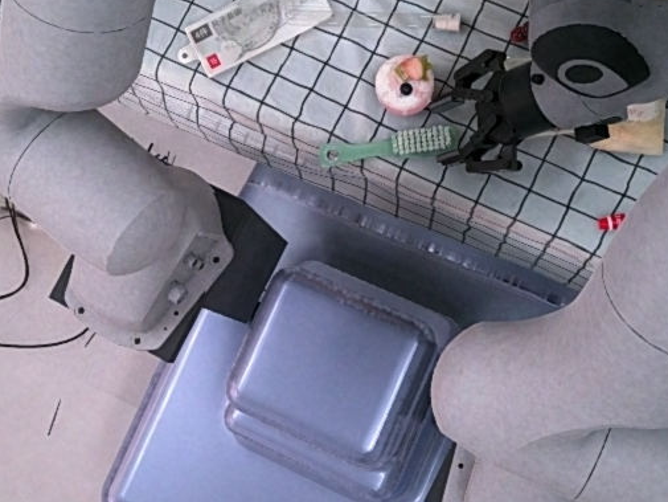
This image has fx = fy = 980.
**Question:** How far does the camera sit from the green brush at <434, 137>?
**Answer:** approx. 1.152 m

**Question:** I'm checking: pixel <558, 239> further than 1.5 m from the camera? Return a boolean.
**Answer:** false

**Question:** Is the clear test tube at <334, 16> in front of pixel <647, 31>, as seen from the camera? Return a boolean.
**Answer:** false

